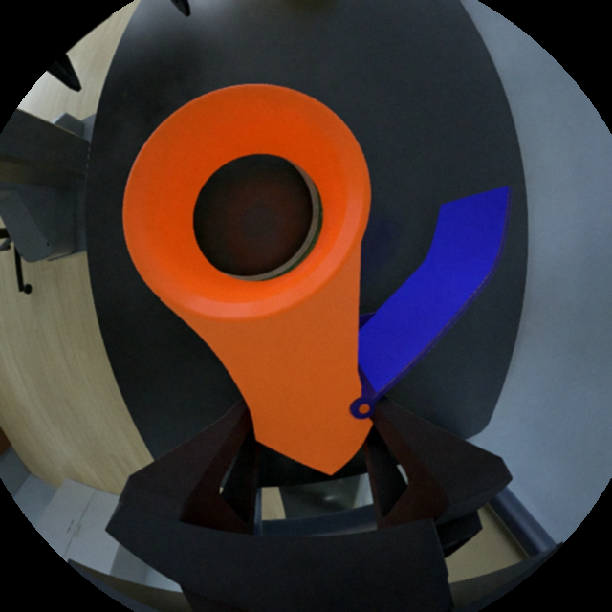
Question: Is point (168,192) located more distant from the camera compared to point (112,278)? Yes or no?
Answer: No.

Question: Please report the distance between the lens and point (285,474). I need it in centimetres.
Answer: 19.6cm.

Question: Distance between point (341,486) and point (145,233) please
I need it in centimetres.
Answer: 86.7cm.

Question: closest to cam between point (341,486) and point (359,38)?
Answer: Point (359,38).

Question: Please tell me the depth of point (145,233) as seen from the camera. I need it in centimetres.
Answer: 6.7cm.

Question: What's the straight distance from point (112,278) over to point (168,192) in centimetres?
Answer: 10.3cm.

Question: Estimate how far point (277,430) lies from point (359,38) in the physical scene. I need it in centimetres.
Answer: 27.0cm.

